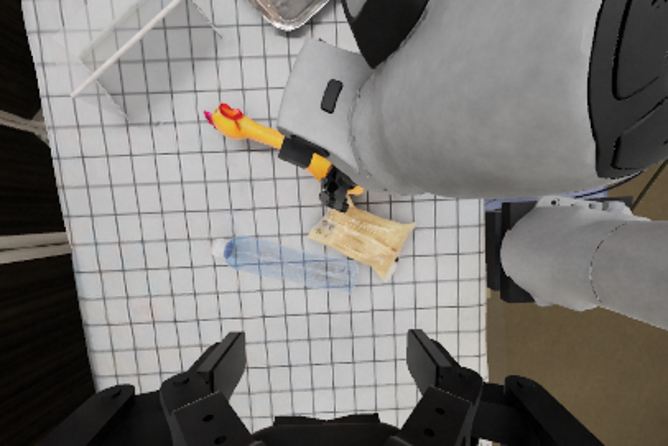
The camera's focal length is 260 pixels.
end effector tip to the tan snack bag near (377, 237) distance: 282 mm
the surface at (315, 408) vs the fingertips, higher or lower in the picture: lower
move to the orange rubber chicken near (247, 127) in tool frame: 114 mm left / 195 mm up / 254 mm forward
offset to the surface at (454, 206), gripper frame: 216 mm right / 85 mm up / 296 mm forward
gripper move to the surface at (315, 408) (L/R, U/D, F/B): 26 mm left / 284 mm down / 308 mm forward
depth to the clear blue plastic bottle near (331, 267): 395 mm
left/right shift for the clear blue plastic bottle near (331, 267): 5 mm right
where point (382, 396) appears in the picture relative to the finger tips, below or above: below
